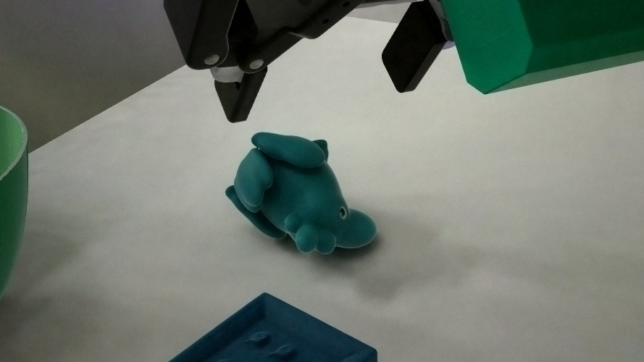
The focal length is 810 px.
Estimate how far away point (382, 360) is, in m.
0.35
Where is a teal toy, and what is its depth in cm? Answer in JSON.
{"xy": [277, 178], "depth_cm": 40.7}
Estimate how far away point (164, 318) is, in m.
0.38
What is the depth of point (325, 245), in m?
0.39
